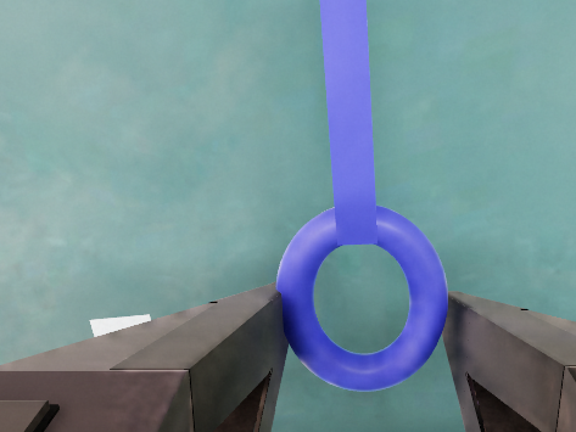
Query: How far away does the blue ring-ended strip at (420, 337) sit from the point where this was shot (cm)? No need to be exact. Write numbers in words.
Result: Fifteen centimetres.
Query: Verify: pixel (413, 292) has smaller depth from the camera than pixel (435, 88). Reply YES or NO.
Result: YES.
Query: whats closer to the camera pixel (393, 372) or pixel (469, 99)
Result: Pixel (393, 372).
Query: At what distance from the camera does pixel (223, 71) appear (cm)? No need to be exact. Write numbers in words.
Result: Nineteen centimetres.
Query: What depth does the camera see pixel (104, 97) at (cm)? No need to be exact. Write numbers in words.
Result: Nineteen centimetres.
Query: how far away is pixel (241, 49) from the camera in this shot
Answer in cm. No need to be exact. Write numbers in words.
Result: Eighteen centimetres.
Query: Find the distance between the blue ring-ended strip at (420, 337) and pixel (393, 372). Answer in cm. No need to be exact. Write numbers in words.
Result: One centimetre.
Query: Q: distance between pixel (413, 292) and pixel (223, 71) (cm)? No need to be exact. Write numbers in words.
Result: Eight centimetres.
